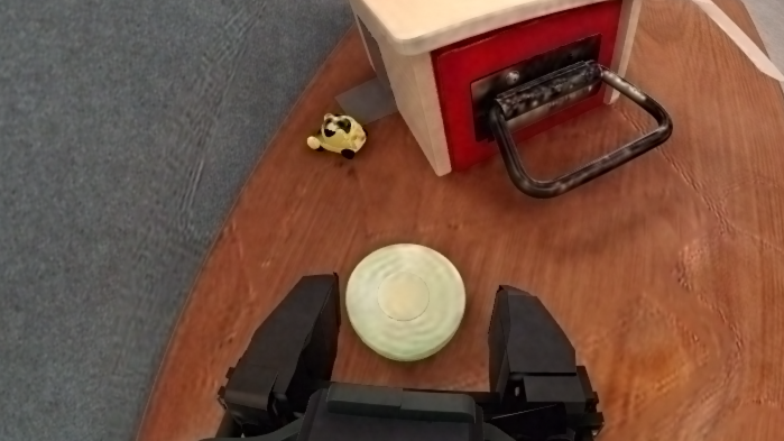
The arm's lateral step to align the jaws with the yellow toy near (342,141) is 0.049m left.
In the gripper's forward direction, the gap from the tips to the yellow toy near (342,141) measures 0.135m.
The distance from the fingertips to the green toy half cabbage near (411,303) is 0.035m.
